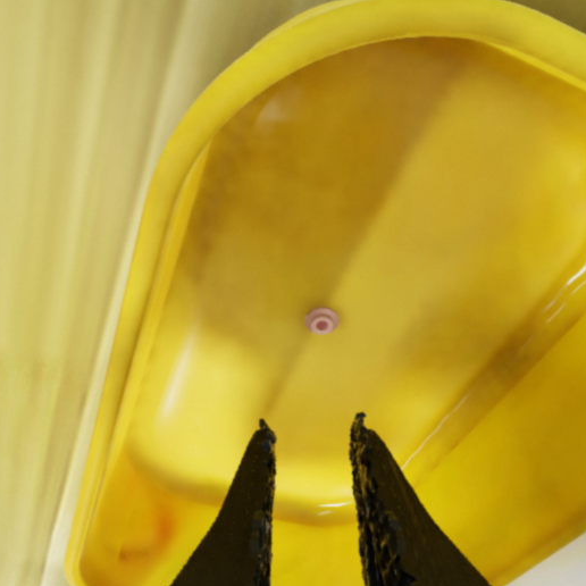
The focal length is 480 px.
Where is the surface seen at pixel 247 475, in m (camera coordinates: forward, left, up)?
(0.098, 0.010, -0.038)

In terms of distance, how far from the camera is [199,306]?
0.160m

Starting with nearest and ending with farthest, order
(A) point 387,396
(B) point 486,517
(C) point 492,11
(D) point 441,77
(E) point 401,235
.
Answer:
(C) point 492,11 → (D) point 441,77 → (E) point 401,235 → (B) point 486,517 → (A) point 387,396

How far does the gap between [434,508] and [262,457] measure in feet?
0.397

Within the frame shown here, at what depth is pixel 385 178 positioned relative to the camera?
13.4 centimetres

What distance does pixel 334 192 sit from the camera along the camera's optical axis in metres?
0.136

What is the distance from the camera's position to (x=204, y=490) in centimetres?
21.9

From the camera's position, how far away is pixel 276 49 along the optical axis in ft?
0.203

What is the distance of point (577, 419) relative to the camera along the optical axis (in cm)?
14.2

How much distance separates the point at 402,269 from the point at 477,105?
0.169 ft

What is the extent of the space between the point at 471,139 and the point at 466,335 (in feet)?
0.231

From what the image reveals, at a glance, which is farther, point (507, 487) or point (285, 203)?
point (507, 487)

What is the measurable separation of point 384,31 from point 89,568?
17.9cm

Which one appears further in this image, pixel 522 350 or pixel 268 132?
pixel 522 350

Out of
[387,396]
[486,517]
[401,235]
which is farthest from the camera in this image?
[387,396]

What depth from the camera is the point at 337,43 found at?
0.062 metres

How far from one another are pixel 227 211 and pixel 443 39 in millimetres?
70

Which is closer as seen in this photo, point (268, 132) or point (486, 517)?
point (268, 132)

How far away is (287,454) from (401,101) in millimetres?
151

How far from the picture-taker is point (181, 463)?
212 mm

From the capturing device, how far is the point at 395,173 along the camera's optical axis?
0.133 m

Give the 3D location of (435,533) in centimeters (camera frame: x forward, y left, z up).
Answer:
(8.3, -2.5, -4.2)

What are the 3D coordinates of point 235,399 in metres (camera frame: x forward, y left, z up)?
(0.187, 0.023, -0.042)
